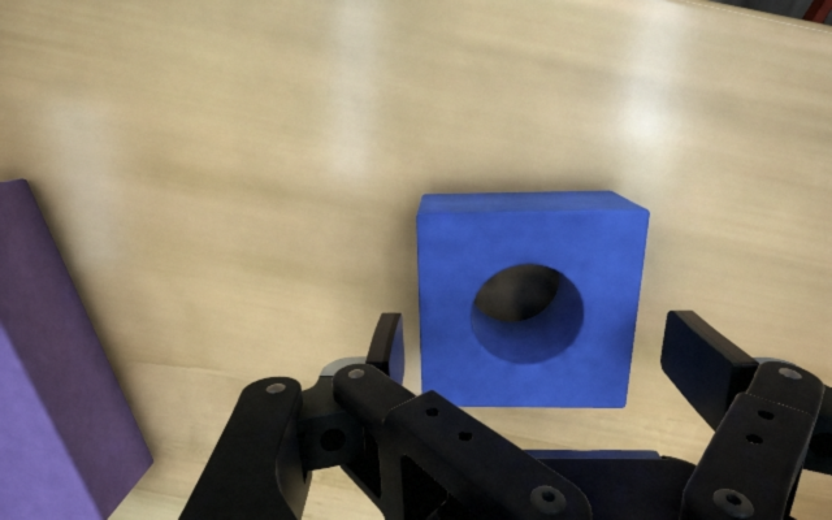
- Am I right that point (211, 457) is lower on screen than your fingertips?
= yep
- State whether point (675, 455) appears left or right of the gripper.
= right
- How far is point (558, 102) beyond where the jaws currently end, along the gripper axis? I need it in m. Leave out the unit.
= 0.031
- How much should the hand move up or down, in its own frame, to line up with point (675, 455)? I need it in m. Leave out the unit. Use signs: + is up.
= -0.082
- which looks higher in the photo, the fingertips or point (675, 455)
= the fingertips
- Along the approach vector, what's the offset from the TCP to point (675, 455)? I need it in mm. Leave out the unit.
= 32
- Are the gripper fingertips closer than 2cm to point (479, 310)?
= nope
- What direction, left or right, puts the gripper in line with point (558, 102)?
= right
